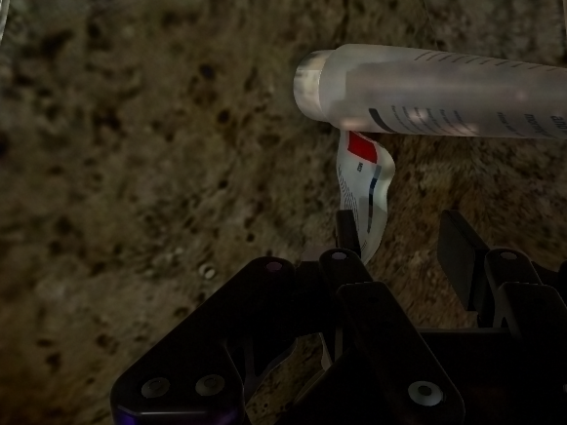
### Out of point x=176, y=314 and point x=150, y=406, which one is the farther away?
point x=176, y=314

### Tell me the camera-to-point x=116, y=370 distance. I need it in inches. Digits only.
7.7

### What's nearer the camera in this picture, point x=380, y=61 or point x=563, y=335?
point x=563, y=335

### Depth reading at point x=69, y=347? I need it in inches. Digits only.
7.1

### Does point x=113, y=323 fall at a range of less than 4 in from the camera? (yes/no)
No.

